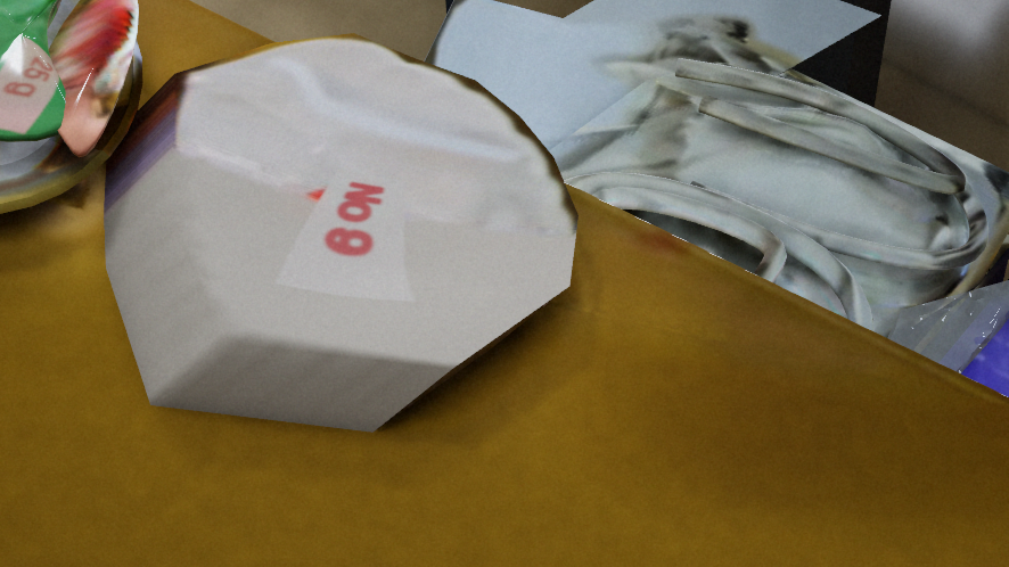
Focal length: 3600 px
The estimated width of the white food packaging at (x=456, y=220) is 23 cm.
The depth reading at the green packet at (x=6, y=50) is 174 cm.
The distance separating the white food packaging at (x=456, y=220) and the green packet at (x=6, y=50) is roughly 23 cm.
